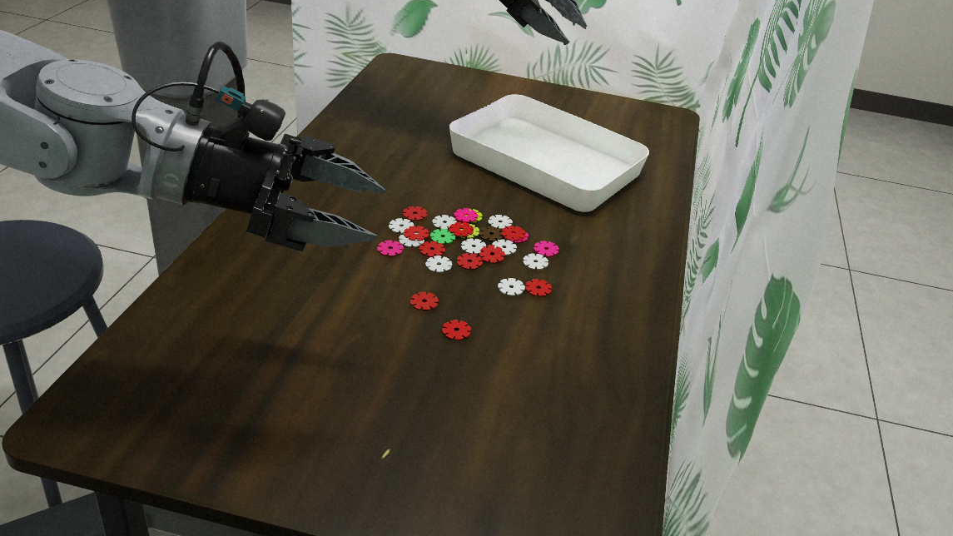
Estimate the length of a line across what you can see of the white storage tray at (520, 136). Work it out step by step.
Physical size ~ 27.4 cm
Opposite edges: (465, 115), (626, 184)
Size in pixels = sqrt((626 - 465)**2 + (184 - 115)**2) = 175 px
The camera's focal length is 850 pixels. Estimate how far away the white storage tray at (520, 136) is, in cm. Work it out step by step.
Depth = focal length * physical size / size in pixels = 850 * 27.4 / 175 = 133.1 cm
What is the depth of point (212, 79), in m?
1.06
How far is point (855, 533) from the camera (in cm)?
168.5
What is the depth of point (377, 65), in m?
1.52
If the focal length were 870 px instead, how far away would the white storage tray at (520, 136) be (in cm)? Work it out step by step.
Depth = focal length * physical size / size in pixels = 870 * 27.4 / 175 = 136.2 cm
